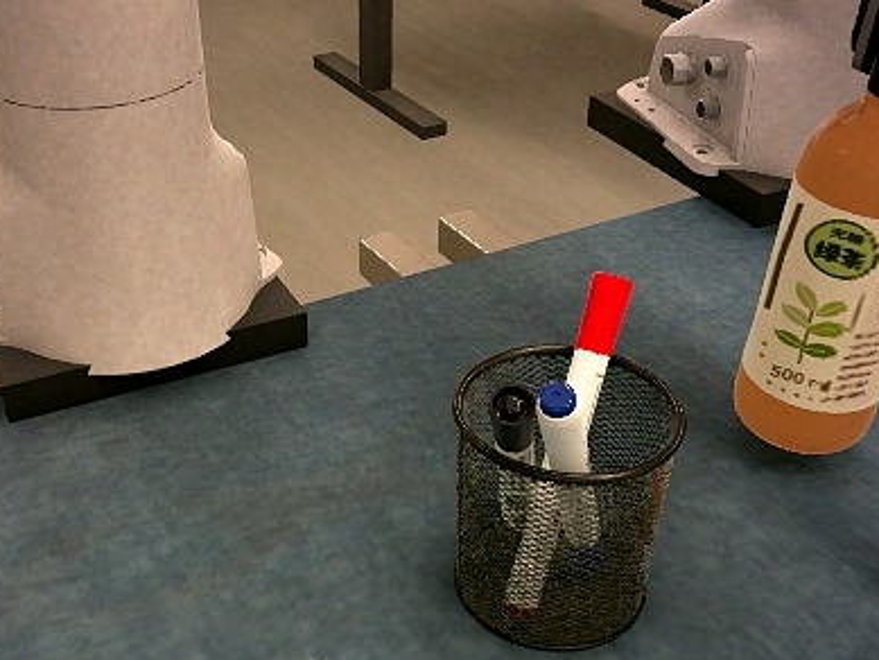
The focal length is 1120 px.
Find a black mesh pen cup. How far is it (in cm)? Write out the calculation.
Location: (584, 627)
Opposite edges: (456, 474), (659, 522)
Apparent size = √((659 - 456)² + (522 - 474)²) = 209 px
Real size ≈ 8.1 cm
Distance from the camera = focal length × real size / apparent size = 1120 × 8.1 / 209 = 43.4 cm
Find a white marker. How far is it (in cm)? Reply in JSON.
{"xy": [557, 407], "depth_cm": 36.7}
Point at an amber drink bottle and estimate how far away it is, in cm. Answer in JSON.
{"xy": [841, 247], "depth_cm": 46.9}
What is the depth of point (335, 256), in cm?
227.0
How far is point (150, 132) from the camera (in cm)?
53.9
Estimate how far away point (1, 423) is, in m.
0.585
